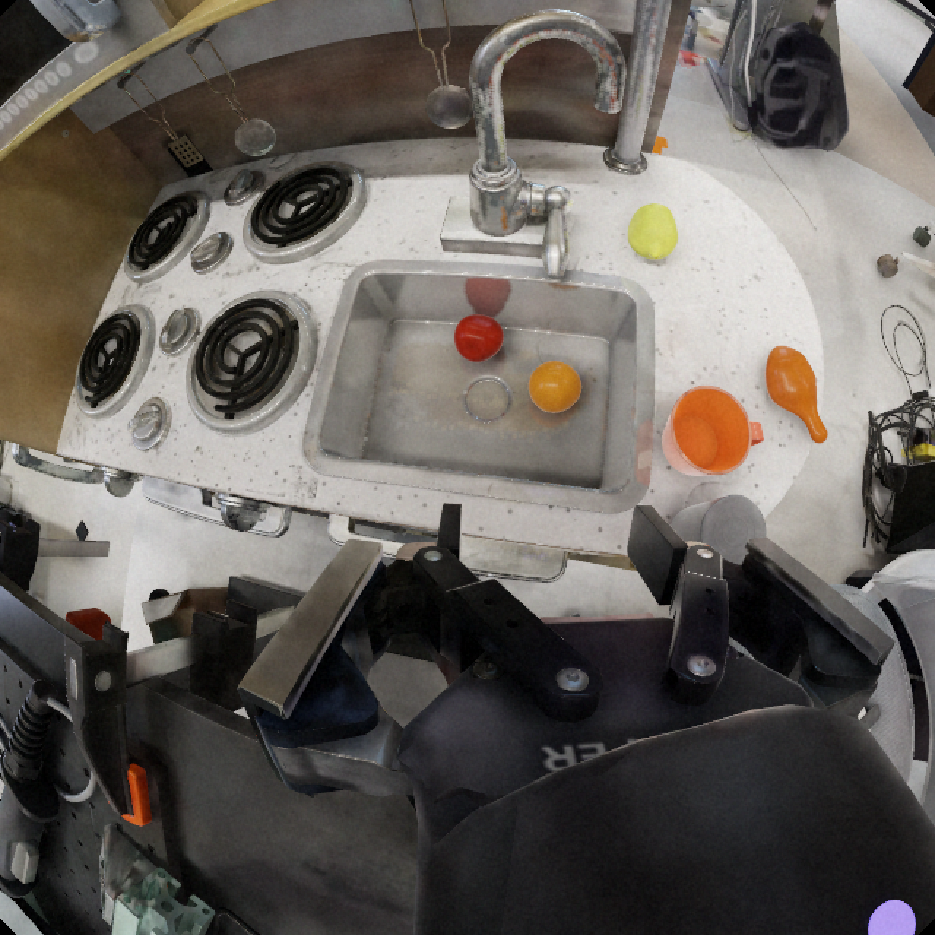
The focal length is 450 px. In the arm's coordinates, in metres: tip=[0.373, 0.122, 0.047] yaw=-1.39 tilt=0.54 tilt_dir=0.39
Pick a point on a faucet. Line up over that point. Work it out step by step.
Faucet: at (498, 50)
Going straight down, the gripper lands at: (535, 532)
Error right in the image ~ -0.013 m
Error up in the image ~ 0.241 m
Image right, in the arm's axes = (cos(yaw), sin(yaw)) = (cos(-1.39), sin(-1.39)) = (0.180, -0.984)
Image up, in the arm's axes = (-sin(yaw), cos(yaw)) = (0.984, 0.180)
Move = error right * image right + error up * image up = -0.013 * (0.180, -0.984) + 0.241 * (0.984, 0.180) = (0.235, 0.056) m
Target = tip + move = (0.373, 0.122) + (0.235, 0.056) = (0.608, 0.178) m
Length of the move = sqrt(0.235**2 + 0.056**2) = 0.242 m
Lined up before the move (within 0.02 m)? 0.242 >= 0.02, so no
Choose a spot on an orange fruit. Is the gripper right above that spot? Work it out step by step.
Orange fruit: at (545, 384)
Going straight down, the gripper lands at: (535, 532)
Error right in the image ~ 0.010 m
Error up in the image ~ 0.114 m
Image right, in the arm's axes = (cos(yaw), sin(yaw)) = (cos(-1.39), sin(-1.39)) = (0.180, -0.984)
Image up, in the arm's axes = (-sin(yaw), cos(yaw)) = (0.984, 0.180)
Move = error right * image right + error up * image up = 0.010 * (0.180, -0.984) + 0.114 * (0.984, 0.180) = (0.114, 0.011) m
Target = tip + move = (0.373, 0.122) + (0.114, 0.011) = (0.487, 0.133) m
Length of the move = sqrt(0.114**2 + 0.011**2) = 0.115 m
Lined up (within 0.02 m)? 0.115 >= 0.02, so no
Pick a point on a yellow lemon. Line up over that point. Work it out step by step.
Yellow lemon: at (656, 243)
Going straight down, the gripper lands at: (535, 532)
Error right in the image ~ 0.099 m
Error up in the image ~ 0.212 m
Image right, in the arm's axes = (cos(yaw), sin(yaw)) = (cos(-1.39), sin(-1.39)) = (0.180, -0.984)
Image up, in the arm's axes = (-sin(yaw), cos(yaw)) = (0.984, 0.180)
Move = error right * image right + error up * image up = 0.099 * (0.180, -0.984) + 0.212 * (0.984, 0.180) = (0.226, -0.059) m
Target = tip + move = (0.373, 0.122) + (0.226, -0.059) = (0.599, 0.063) m
Length of the move = sqrt(0.226**2 + (-0.059)**2) = 0.234 m
Lined up before the move (within 0.02 m)? 0.234 >= 0.02, so no
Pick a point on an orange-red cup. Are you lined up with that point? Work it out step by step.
Orange-red cup: at (688, 443)
Going straight down, the gripper lands at: (535, 532)
Error right in the image ~ 0.110 m
Error up in the image ~ 0.060 m
Image right, in the arm's axes = (cos(yaw), sin(yaw)) = (cos(-1.39), sin(-1.39)) = (0.180, -0.984)
Image up, in the arm's axes = (-sin(yaw), cos(yaw)) = (0.984, 0.180)
Move = error right * image right + error up * image up = 0.110 * (0.180, -0.984) + 0.060 * (0.984, 0.180) = (0.079, -0.097) m
Target = tip + move = (0.373, 0.122) + (0.079, -0.097) = (0.452, 0.025) m
Length of the move = sqrt(0.079**2 + (-0.097)**2) = 0.125 m
Lined up (within 0.02 m)? 0.125 >= 0.02, so no
